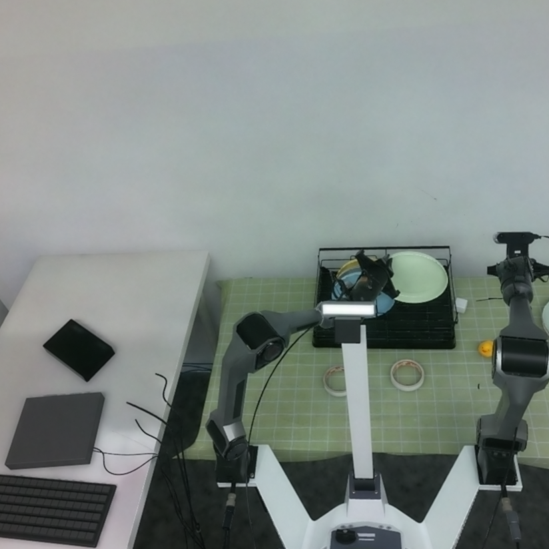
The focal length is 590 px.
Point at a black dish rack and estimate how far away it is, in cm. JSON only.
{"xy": [418, 247], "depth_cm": 181.5}
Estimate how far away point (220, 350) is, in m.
1.789
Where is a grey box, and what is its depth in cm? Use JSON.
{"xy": [38, 426], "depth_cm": 153.7}
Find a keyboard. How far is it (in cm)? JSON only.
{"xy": [64, 519], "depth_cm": 138.4}
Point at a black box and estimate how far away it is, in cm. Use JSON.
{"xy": [68, 350], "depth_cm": 169.6}
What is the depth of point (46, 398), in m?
1.593
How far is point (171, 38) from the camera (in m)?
1.414
